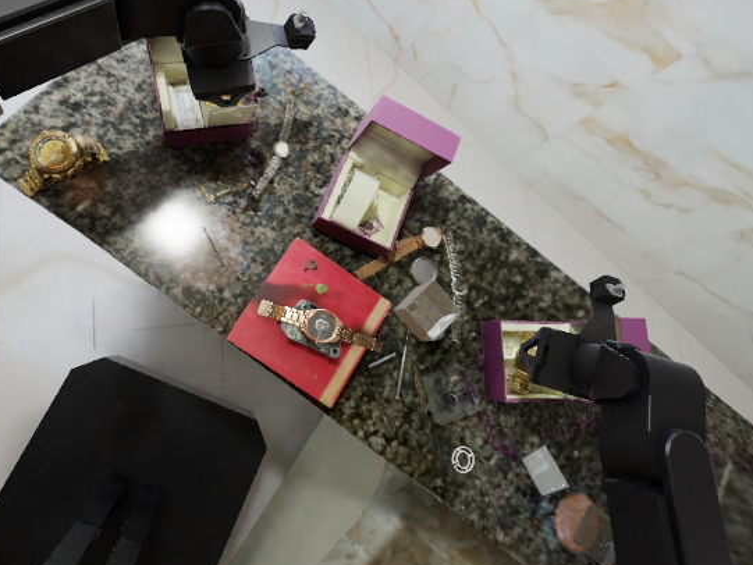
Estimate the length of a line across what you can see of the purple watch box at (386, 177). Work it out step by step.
Actual size ≈ 19.6 cm
Opposite edges: (352, 243), (421, 114)
Apparent size = √((421 − 352)² + (243 − 114)²) = 146 px
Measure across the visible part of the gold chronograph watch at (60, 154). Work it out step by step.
Actual size ≈ 8.6 cm
Opposite edges: (26, 171), (93, 138)
Apparent size = √((93 − 26)² + (171 − 138)²) = 75 px
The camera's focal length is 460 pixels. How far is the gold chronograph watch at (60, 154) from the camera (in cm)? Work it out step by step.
Distance from the camera = focal length × actual size / apparent size = 460 × 8.6 / 75 = 52.7 cm
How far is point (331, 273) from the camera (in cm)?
61.7
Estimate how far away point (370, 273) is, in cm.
65.3
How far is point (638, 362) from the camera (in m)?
0.417
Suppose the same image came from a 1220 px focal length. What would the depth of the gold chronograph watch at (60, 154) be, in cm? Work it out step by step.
Distance from the camera = focal length × actual size / apparent size = 1220 × 8.6 / 75 = 139.9 cm
